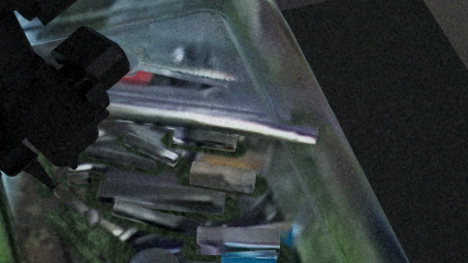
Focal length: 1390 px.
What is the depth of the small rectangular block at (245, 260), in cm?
119.1
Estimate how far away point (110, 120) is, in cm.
132.1
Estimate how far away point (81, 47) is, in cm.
117.5
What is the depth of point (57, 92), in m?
1.110
